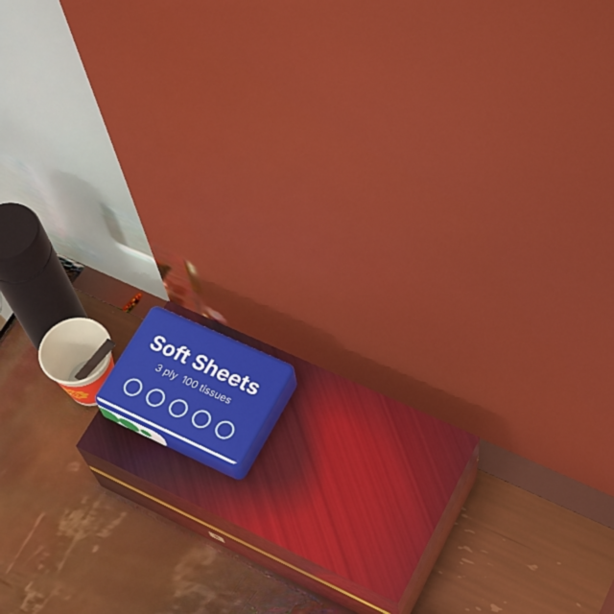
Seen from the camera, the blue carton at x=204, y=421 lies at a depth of 4 feet.
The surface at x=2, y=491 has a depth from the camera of 4 feet.
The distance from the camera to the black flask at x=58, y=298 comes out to 4 feet.
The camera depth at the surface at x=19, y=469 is 4 feet.
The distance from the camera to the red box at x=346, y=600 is 4 feet.
